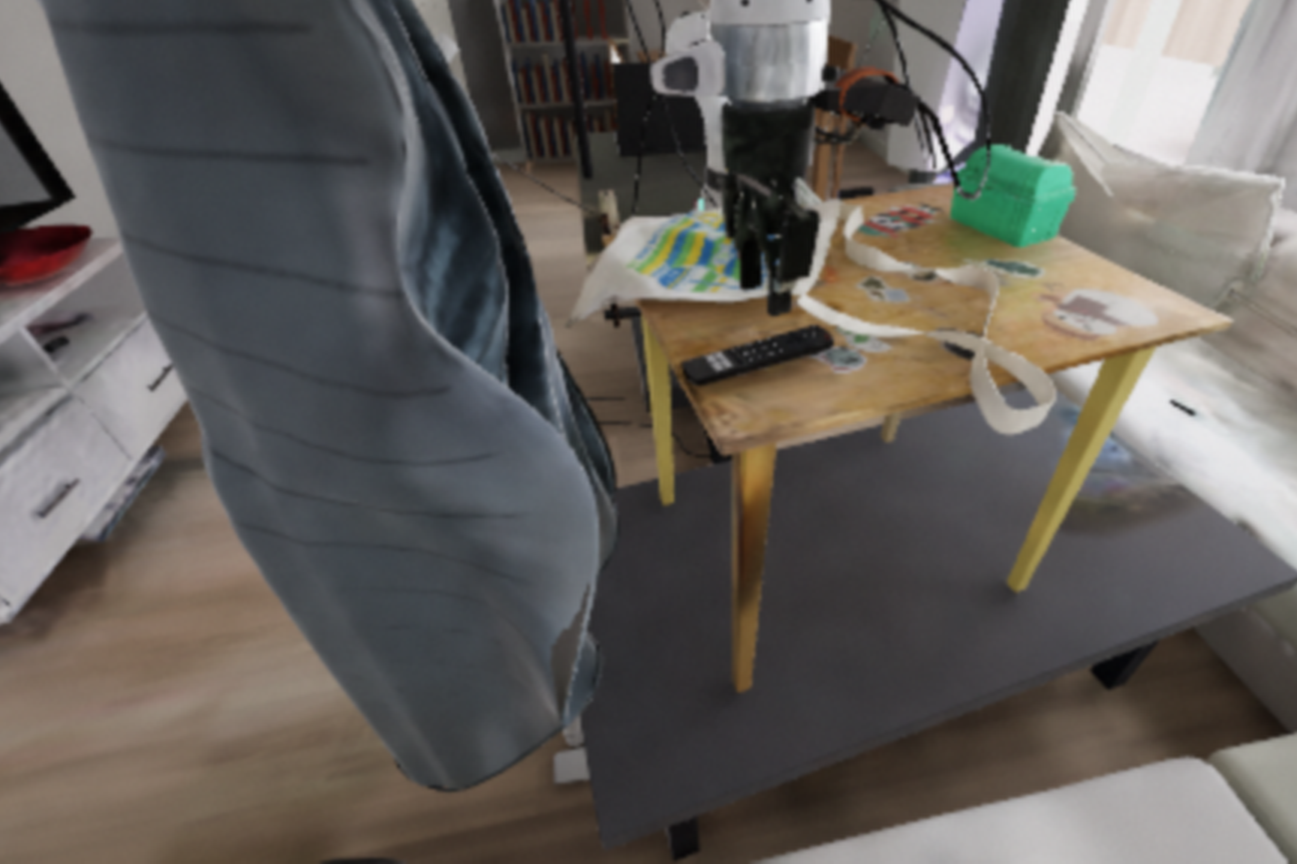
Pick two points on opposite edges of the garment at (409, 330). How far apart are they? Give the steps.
Real size: about 28.0 cm
Edges: (196, 416), (535, 281)
Size in the image = sqrt((535 - 196)^2 + (416 - 281)^2) = 365 px
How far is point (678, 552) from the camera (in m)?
1.100
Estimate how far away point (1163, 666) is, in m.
1.371
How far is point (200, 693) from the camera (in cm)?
135.3
